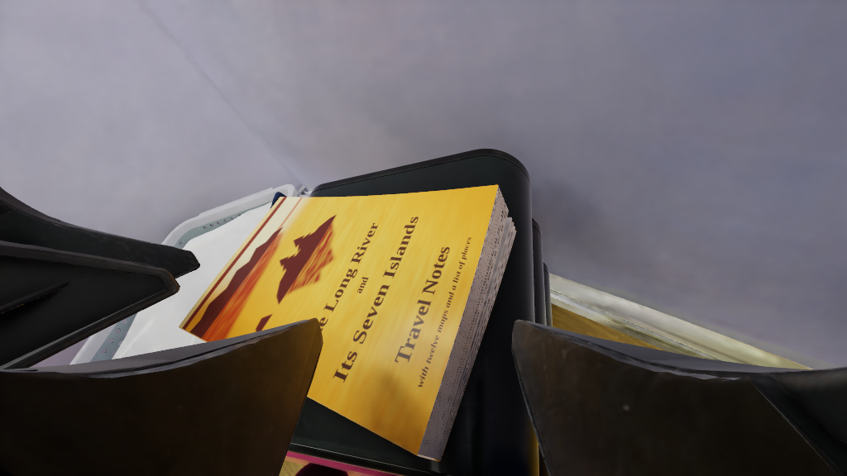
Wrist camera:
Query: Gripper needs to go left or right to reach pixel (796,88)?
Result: right
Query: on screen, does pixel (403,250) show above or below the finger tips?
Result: above
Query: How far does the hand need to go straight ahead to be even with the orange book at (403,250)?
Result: approximately 4.9 cm
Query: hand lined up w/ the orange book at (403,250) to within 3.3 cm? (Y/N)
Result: Y
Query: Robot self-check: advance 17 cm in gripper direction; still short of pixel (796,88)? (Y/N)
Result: N
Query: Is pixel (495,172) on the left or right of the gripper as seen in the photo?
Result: right
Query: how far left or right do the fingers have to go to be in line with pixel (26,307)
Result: left: 15.4 cm
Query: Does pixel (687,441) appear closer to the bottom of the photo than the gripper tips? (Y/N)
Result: Y
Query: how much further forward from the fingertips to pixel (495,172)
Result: approximately 12.2 cm
